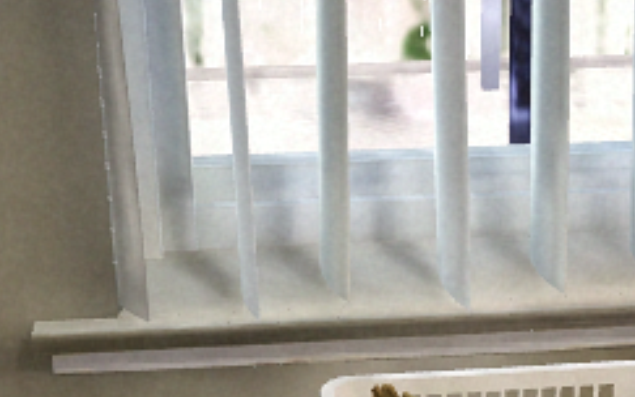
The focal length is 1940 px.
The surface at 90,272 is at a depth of 1.48 m.
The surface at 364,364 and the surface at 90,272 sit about 0.22 m from each other.
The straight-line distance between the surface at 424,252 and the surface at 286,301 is 0.14 m.
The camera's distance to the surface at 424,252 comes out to 1.59 m.
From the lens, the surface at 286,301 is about 1.51 m away.
